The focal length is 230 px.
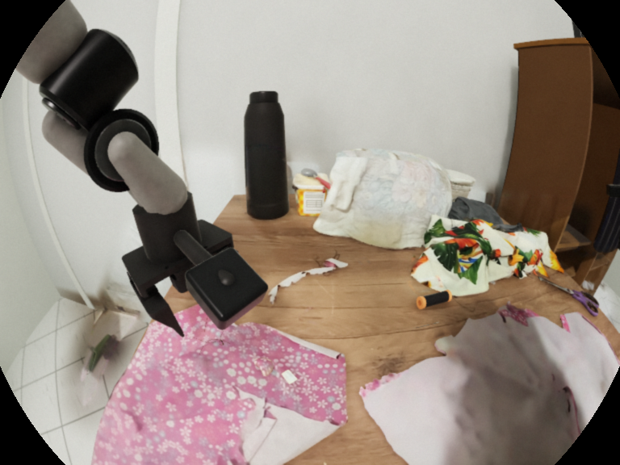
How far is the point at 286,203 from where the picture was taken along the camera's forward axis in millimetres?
565

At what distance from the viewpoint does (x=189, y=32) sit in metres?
0.462

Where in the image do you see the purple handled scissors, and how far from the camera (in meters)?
(567, 291), 0.269 meters

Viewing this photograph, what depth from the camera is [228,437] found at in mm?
146

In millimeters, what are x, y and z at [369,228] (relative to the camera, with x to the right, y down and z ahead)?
(123, -8, 472)

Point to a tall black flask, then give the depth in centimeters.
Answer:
(261, 157), 47.9 centimeters

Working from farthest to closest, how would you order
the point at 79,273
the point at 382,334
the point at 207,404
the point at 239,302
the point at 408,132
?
the point at 79,273 > the point at 408,132 > the point at 382,334 > the point at 207,404 > the point at 239,302

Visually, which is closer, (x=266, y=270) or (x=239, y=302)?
(x=239, y=302)

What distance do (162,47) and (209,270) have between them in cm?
80.3

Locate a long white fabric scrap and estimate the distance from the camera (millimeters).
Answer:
(328, 261), 394 millimeters

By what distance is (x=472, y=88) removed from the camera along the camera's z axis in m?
0.542

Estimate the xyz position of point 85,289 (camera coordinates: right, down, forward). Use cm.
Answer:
(-150.9, 38.2, 100.7)

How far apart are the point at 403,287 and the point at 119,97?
16.21 inches

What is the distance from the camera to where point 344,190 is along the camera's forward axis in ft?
1.595

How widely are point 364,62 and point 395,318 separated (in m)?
0.659

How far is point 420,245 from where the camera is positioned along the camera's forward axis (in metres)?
0.448

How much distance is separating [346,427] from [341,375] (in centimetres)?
5.9

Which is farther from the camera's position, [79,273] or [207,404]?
[79,273]

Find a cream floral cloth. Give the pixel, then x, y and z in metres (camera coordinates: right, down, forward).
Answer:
(469, 245), at (0.285, 0.022, 0.348)

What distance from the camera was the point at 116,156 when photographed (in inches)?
3.93

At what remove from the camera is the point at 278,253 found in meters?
0.428
